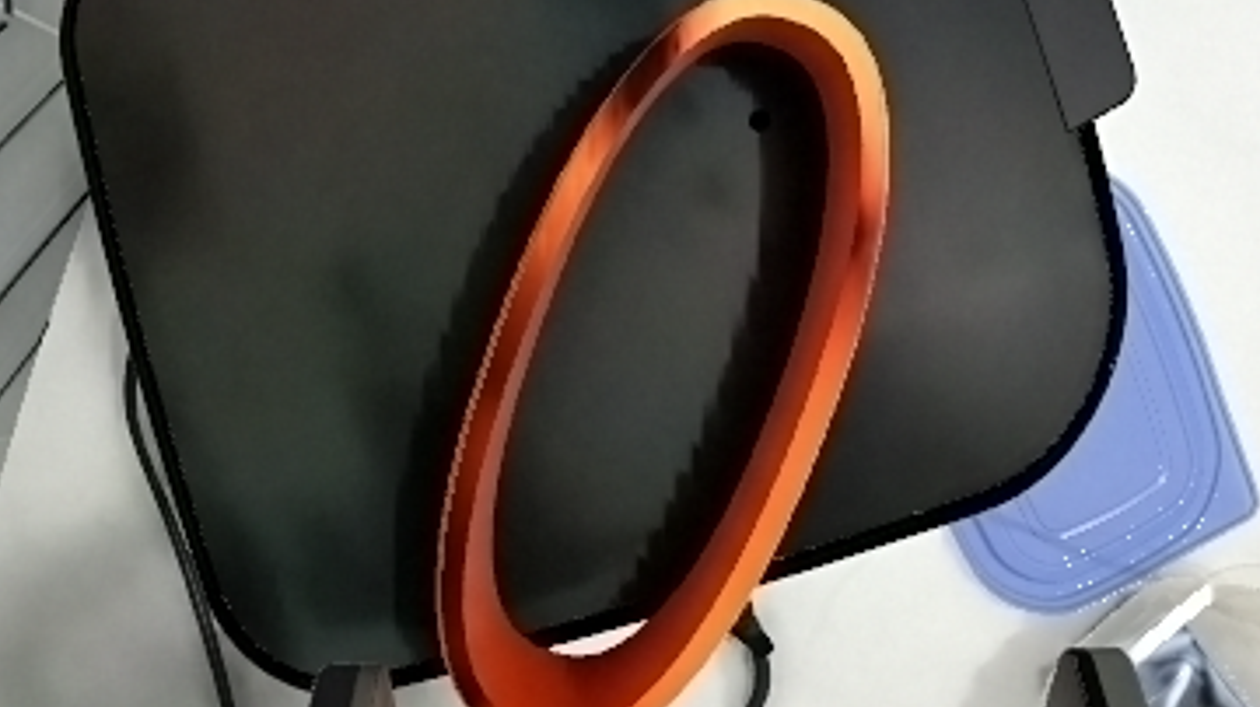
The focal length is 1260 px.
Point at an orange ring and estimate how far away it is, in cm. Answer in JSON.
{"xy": [666, 659], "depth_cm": 16.8}
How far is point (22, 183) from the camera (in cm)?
38.7
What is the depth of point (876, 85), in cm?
16.3
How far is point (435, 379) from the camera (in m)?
0.19
